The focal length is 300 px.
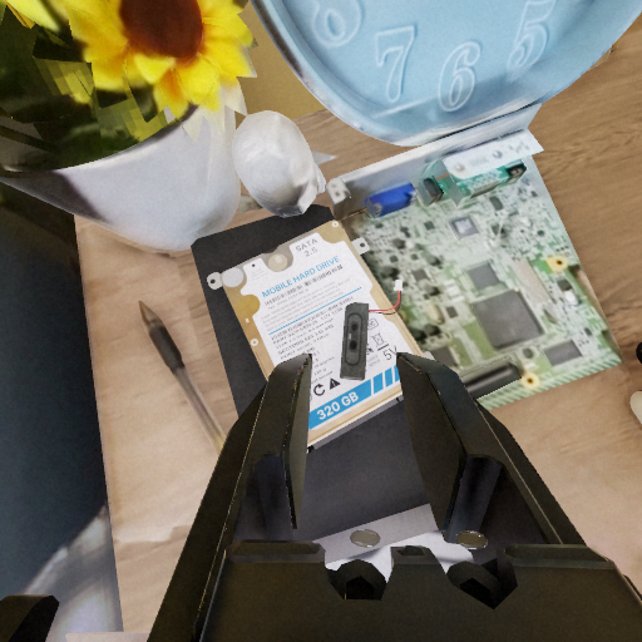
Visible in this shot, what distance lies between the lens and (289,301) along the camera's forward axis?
5.84 inches

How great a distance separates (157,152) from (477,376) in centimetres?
18.2

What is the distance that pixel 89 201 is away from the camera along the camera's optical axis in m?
0.12

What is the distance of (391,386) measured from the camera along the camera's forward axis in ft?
0.44

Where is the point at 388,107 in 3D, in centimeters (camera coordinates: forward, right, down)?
(17.8, 4.0, -12.8)

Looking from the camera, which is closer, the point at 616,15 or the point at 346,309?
the point at 346,309

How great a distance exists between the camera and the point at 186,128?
0.11 meters

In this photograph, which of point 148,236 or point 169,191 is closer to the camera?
point 169,191

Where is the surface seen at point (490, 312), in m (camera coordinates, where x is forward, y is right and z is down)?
(0.176, 0.101, -0.005)

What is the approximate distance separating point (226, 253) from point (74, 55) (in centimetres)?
9.2

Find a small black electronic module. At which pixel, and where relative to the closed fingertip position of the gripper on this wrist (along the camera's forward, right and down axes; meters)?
[354,345], offset (0.026, 0.003, -0.003)

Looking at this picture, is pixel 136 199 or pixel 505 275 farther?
pixel 505 275

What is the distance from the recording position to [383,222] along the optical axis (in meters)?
0.20

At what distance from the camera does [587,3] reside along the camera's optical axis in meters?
0.18

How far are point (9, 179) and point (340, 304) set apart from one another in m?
0.14

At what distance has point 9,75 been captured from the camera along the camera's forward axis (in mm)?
103

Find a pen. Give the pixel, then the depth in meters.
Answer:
(152, 327), 0.177 meters

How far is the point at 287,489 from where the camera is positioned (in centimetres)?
6.1

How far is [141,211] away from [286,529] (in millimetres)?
143
